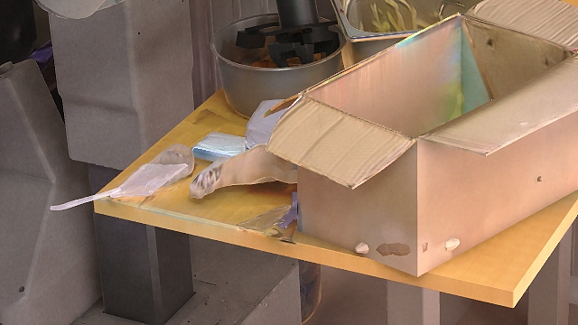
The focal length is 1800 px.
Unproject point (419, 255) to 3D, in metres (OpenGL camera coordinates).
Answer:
(0.161, -0.114, -2.219)

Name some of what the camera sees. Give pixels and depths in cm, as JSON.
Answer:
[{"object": "plastic bag", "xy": [175, 154], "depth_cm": 247.8}, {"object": "cardboard box", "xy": [363, 121], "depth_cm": 217.9}]

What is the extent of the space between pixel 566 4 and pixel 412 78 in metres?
0.231

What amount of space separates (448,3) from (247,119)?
0.383 m

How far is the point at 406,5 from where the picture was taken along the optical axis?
2.765 metres

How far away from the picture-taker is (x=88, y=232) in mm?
3134

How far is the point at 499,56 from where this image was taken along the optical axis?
2419mm

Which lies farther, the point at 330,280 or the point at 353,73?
the point at 330,280

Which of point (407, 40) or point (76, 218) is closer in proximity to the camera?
point (407, 40)

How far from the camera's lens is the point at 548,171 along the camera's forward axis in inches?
92.47

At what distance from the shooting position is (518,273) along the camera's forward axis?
87.89 inches

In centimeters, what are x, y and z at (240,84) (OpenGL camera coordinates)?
(-6.9, 11.2, -259.1)

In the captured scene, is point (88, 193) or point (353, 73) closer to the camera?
point (353, 73)

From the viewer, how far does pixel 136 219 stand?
7.979ft

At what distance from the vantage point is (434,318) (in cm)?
267.5

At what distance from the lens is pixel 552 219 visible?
2.342 meters

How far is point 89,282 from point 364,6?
2.473ft

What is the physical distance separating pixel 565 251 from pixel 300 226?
101.9cm
